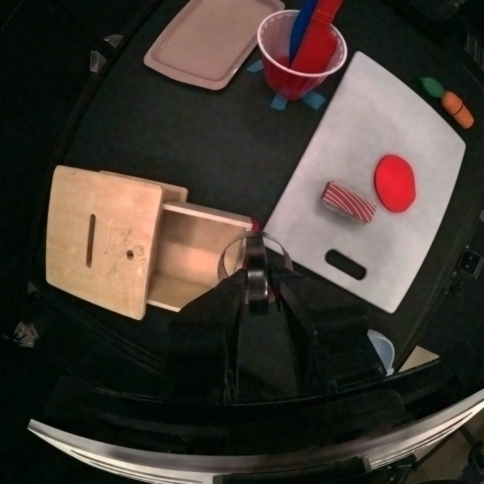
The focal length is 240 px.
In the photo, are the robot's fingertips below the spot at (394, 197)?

Yes.

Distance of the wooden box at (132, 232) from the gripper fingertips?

14.5 centimeters.

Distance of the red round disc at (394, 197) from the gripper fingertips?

28.4 centimeters.

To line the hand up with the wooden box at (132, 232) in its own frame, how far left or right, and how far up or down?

Left: 11.9 centimeters, down: 1.2 centimeters.

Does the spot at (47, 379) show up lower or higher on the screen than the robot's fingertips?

Lower.

